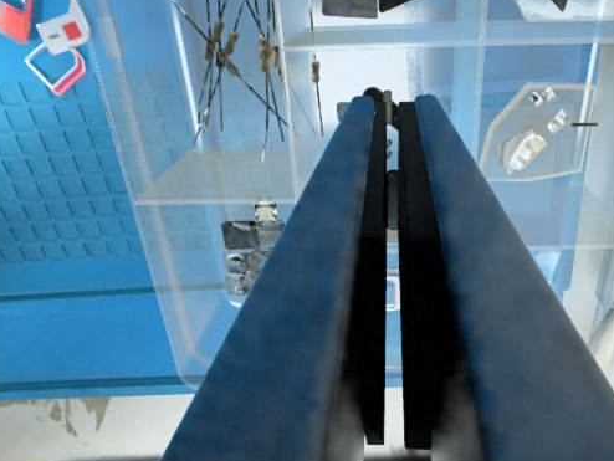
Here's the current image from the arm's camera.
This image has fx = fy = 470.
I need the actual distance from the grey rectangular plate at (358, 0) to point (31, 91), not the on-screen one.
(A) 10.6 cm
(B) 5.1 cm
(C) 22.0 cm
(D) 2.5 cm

A

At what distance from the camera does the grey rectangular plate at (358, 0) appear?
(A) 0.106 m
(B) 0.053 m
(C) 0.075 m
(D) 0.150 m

A

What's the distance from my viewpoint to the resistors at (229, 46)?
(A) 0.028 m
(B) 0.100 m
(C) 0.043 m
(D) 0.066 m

B

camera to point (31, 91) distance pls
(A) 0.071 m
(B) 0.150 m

B

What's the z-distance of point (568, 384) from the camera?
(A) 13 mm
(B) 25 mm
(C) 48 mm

B

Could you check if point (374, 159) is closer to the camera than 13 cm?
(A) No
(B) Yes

B

